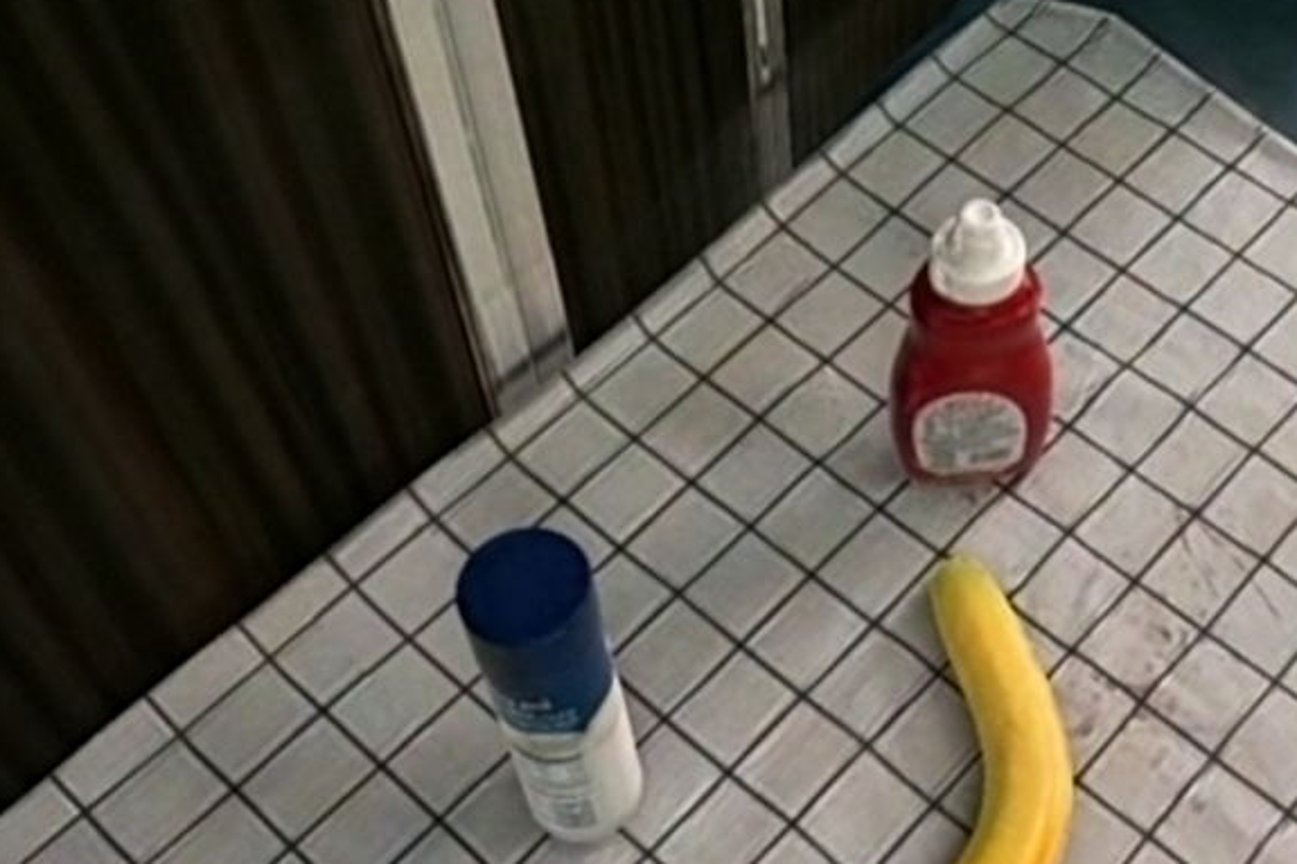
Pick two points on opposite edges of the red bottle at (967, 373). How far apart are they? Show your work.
Physical span ≈ 7.2 cm
Edge pixels: (890, 373), (1052, 373)
Span in the image = 1052 − 890 = 162 px
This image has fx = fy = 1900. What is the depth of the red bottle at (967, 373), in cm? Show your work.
Depth = focal length × physical span / span in the image = 1900 × 7.2 / 162 = 84.4 cm
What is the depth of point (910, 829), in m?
0.790
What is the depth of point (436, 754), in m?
0.811
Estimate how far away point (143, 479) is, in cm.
85.6
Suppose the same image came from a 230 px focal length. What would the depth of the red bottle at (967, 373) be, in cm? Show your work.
Depth = focal length × physical span / span in the image = 230 × 7.2 / 162 = 10.2 cm
